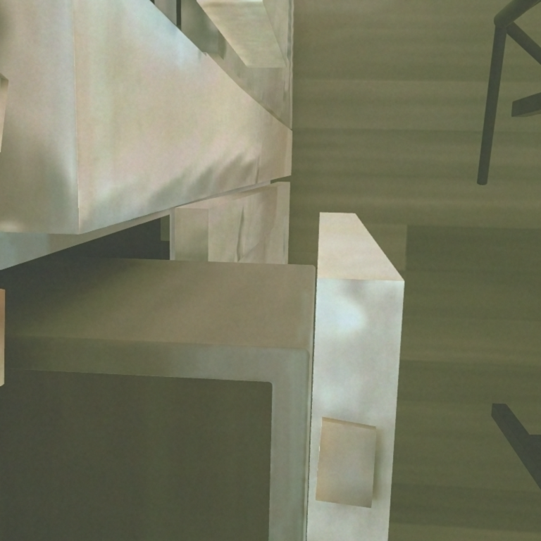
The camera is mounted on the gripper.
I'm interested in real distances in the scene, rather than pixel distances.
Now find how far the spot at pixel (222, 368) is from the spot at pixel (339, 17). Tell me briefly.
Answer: Estimated: 89.9 cm.
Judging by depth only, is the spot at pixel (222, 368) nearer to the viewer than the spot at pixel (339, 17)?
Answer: Yes
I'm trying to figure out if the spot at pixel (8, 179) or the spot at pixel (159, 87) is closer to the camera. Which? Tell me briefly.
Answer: Should be the spot at pixel (8, 179).
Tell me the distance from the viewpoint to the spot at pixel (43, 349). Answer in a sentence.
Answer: That's 17.4 cm.
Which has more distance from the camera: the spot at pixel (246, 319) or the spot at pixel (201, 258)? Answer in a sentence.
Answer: It would be the spot at pixel (201, 258).
